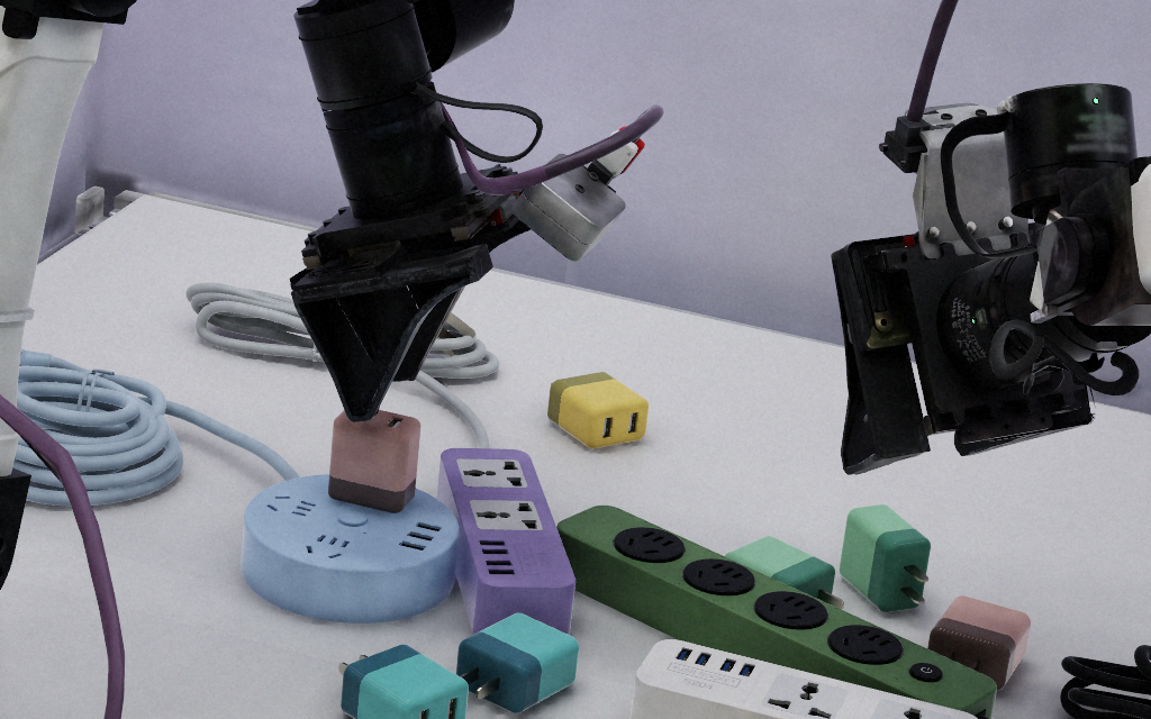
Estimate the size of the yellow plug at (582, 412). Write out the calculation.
Actual size ≈ 6.0 cm
Opposite edges: (548, 418), (647, 401)
Size in pixels = sqrt((647 - 548)^2 + (418 - 401)^2) = 100 px
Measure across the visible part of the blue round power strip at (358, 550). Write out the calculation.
Actual size ≈ 10.7 cm
Opposite edges: (242, 539), (456, 560)
Size in pixels = sqrt((456 - 242)^2 + (560 - 539)^2) = 215 px
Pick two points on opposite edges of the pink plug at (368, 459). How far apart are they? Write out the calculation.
Actual size ≈ 4.5 cm
Opposite edges: (330, 456), (417, 464)
Size in pixels = sqrt((417 - 330)^2 + (464 - 456)^2) = 87 px
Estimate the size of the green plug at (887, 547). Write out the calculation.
Actual size ≈ 5.5 cm
Opposite edges: (878, 608), (893, 510)
Size in pixels = sqrt((893 - 878)^2 + (608 - 510)^2) = 99 px
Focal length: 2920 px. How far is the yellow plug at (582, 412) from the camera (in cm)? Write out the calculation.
Depth = focal length * actual size / size in pixels = 2920 * 6.0 / 100 = 175.2 cm
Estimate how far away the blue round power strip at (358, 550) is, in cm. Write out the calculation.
Depth = focal length * actual size / size in pixels = 2920 * 10.7 / 215 = 145.3 cm
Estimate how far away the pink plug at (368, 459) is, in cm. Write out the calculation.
Depth = focal length * actual size / size in pixels = 2920 * 4.5 / 87 = 151.0 cm
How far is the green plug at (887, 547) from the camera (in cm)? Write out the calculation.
Depth = focal length * actual size / size in pixels = 2920 * 5.5 / 99 = 162.2 cm
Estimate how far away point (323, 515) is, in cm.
148.8
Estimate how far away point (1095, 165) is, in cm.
125.7
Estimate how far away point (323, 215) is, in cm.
199.4
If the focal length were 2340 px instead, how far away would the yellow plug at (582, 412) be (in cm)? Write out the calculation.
Depth = focal length * actual size / size in pixels = 2340 * 6.0 / 100 = 140.4 cm
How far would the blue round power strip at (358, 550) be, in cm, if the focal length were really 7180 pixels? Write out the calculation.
Depth = focal length * actual size / size in pixels = 7180 * 10.7 / 215 = 357.3 cm
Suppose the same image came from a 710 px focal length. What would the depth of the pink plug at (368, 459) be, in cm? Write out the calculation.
Depth = focal length * actual size / size in pixels = 710 * 4.5 / 87 = 36.7 cm
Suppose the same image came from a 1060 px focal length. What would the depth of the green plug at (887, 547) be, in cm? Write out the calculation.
Depth = focal length * actual size / size in pixels = 1060 * 5.5 / 99 = 58.9 cm
